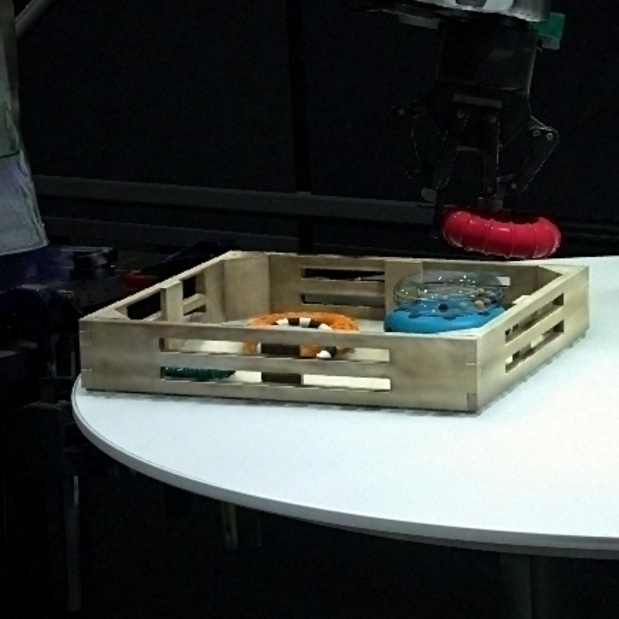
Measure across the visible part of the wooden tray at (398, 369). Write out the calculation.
Real span ≈ 37.1 cm
Opposite edges: (79, 320), (573, 341)
Span in the image = sqrt((573 - 79)^2 + (341 - 320)^2) = 494 px
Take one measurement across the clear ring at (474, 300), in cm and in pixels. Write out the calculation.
Real span ≈ 8.3 cm
Opposite edges: (393, 293), (504, 293)
Span in the image = 504 - 393 = 111 px
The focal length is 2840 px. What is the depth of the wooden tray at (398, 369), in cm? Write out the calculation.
Depth = focal length * real span / span in the image = 2840 * 37.1 / 494 = 213.3 cm
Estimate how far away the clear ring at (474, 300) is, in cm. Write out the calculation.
Depth = focal length * real span / span in the image = 2840 * 8.3 / 111 = 212.4 cm
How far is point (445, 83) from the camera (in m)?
2.24
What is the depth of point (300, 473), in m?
1.80
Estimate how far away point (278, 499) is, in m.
1.74
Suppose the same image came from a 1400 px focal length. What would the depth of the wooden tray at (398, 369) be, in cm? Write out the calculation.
Depth = focal length * real span / span in the image = 1400 * 37.1 / 494 = 105.1 cm
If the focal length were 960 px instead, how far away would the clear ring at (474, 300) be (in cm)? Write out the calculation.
Depth = focal length * real span / span in the image = 960 * 8.3 / 111 = 71.8 cm
